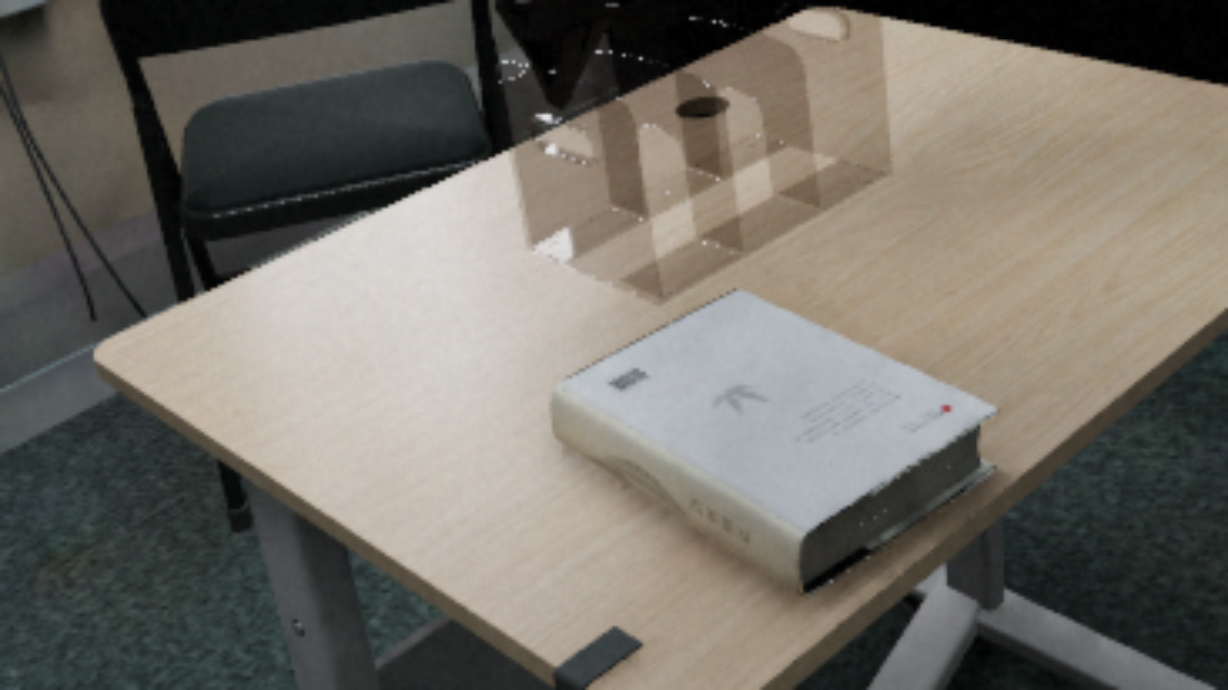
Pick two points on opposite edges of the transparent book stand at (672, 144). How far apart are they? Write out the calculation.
Real size ≈ 28.3 cm
Edges: (519, 210), (882, 56)
Size in the image = √((882 - 519)² + (210 - 56)²) = 394 px
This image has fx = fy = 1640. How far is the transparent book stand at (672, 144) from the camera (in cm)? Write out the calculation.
Distance = focal length × real size / size in the image = 1640 × 28.3 / 394 = 117.8 cm
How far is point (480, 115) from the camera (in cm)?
210.4
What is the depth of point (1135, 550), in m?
1.797
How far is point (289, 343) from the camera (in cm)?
113.2
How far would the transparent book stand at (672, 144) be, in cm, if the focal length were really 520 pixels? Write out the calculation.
Distance = focal length × real size / size in the image = 520 × 28.3 / 394 = 37.4 cm
